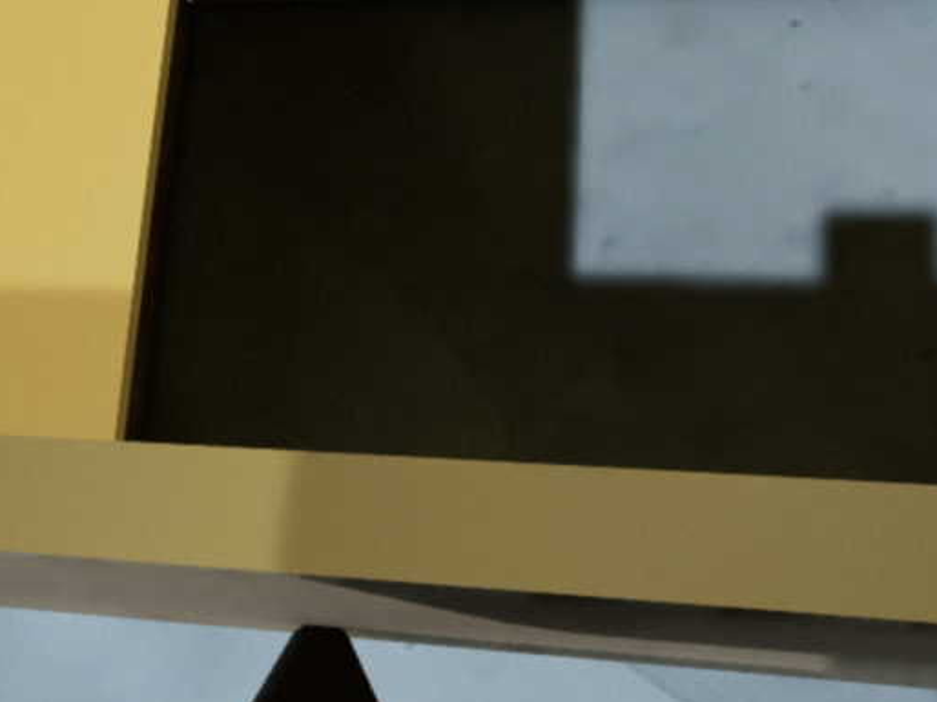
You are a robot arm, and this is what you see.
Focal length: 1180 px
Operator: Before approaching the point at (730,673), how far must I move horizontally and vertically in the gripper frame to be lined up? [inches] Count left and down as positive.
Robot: [-5.7, 9.7]
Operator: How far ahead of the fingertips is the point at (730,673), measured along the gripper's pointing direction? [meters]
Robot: 0.261
